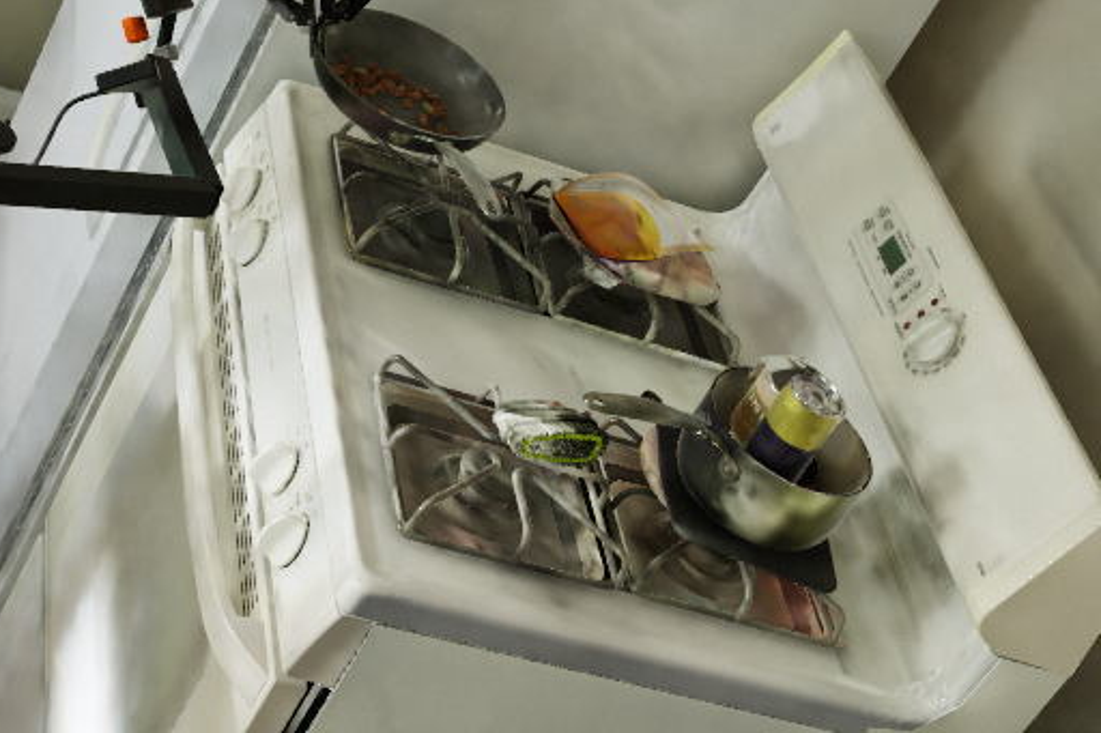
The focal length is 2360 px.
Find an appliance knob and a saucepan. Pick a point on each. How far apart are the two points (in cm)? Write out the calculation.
Appliance knob: at (923, 338), depth ≈ 220.3 cm
Saucepan: at (809, 516), depth ≈ 207.5 cm
Difference across the image ≈ 19.7 cm
Depth difference = 220.3 - 207.5 = 12.8 cm
Total distance = sqrt(difference across the image^2 + depth difference^2) = sqrt(19.7^2 + 12.8^2) = 23.5 cm
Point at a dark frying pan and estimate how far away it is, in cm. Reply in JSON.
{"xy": [416, 44], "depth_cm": 241.1}
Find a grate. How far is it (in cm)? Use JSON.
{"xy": [723, 329], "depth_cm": 243.0}
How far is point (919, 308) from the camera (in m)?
2.25
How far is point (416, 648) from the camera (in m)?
1.94
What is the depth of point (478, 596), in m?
1.94
